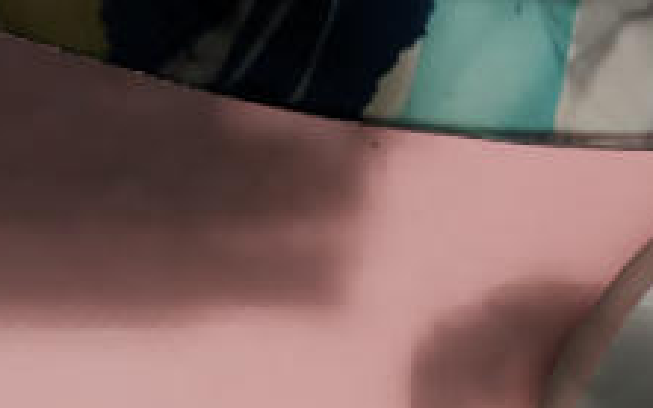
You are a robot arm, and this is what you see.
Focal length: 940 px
the surface at (639, 359) vs the surface at (146, 238) farther = The surface at (639, 359).
the surface at (630, 279) distance from viewpoint = 33cm.
lens-to-surface at (403, 382) distance = 31cm.
the surface at (7, 285) depth value = 26cm.
shallower of the surface at (122, 246) and the surface at (574, 329) = The surface at (122, 246).
est. distance the surface at (403, 382) to the surface at (122, 246) = 11cm.
